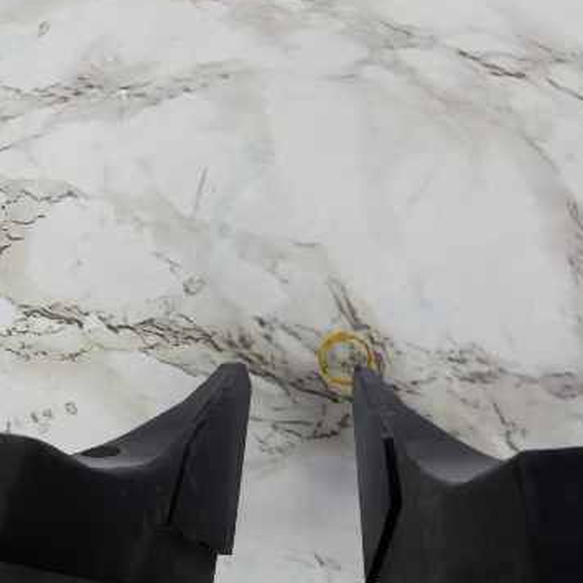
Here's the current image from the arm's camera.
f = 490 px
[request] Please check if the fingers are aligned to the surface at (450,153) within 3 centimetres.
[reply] nope
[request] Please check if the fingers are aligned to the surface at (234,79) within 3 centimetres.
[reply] nope
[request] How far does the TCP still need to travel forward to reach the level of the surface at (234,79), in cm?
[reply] 9.6
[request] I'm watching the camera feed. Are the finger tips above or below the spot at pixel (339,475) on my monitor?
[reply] above
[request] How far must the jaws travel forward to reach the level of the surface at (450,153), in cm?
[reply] 7.7
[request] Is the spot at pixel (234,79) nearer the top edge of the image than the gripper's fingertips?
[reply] yep
